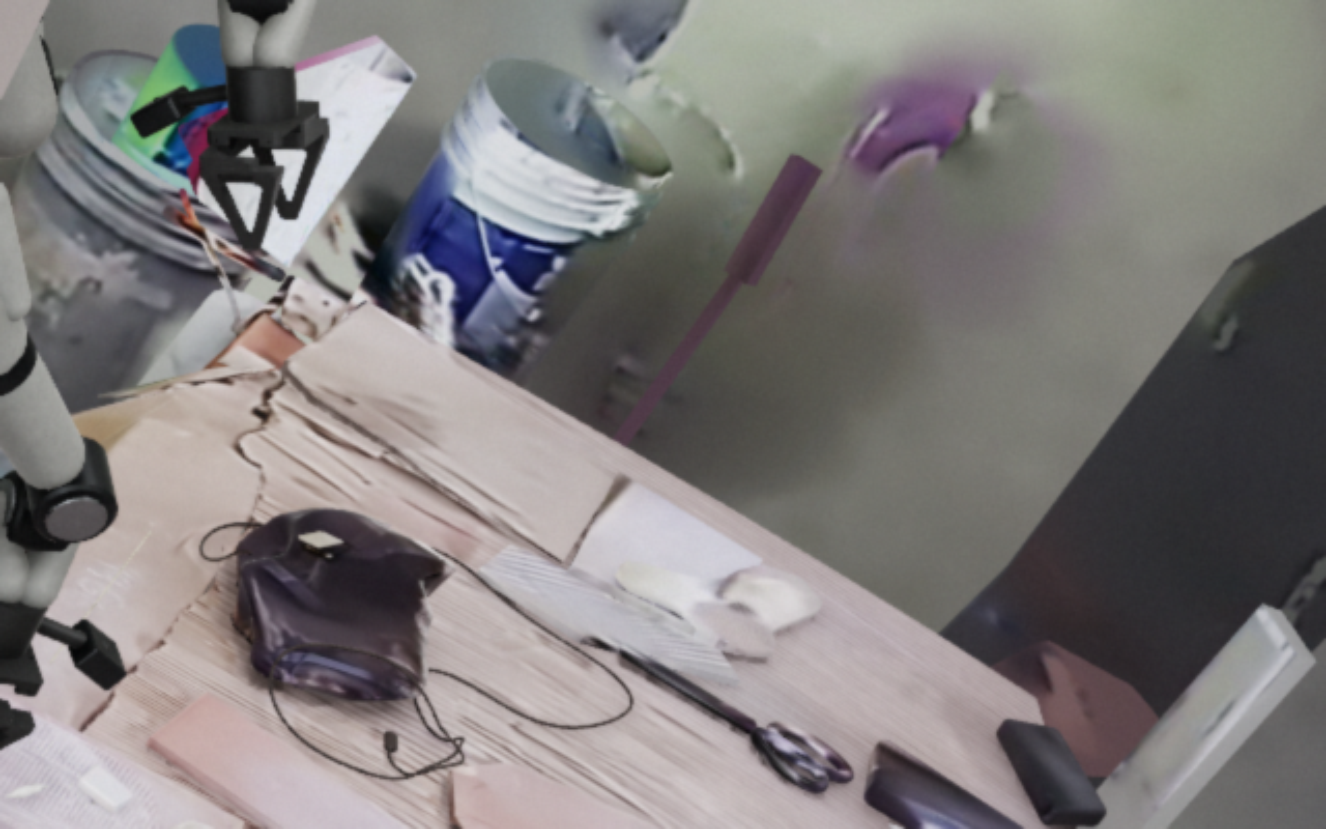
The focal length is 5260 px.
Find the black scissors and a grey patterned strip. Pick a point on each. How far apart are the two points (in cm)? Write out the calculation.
Black scissors: pixel (796, 753), depth ≈ 474.7 cm
Grey patterned strip: pixel (568, 595), depth ≈ 479.4 cm
Offset across the image ≈ 25.0 cm
Depth offset = 479.4 - 474.7 = 4.7 cm
Total distance = sqrt(offset across the image^2 + depth offset^2) = sqrt(25.0^2 + 4.7^2) = 25.4 cm
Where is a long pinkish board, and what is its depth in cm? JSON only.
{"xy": [266, 761], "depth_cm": 431.2}
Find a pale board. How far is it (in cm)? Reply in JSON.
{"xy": [628, 527], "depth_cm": 495.9}
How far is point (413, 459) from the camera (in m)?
4.895
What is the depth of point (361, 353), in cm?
503.3
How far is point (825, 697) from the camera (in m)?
4.904
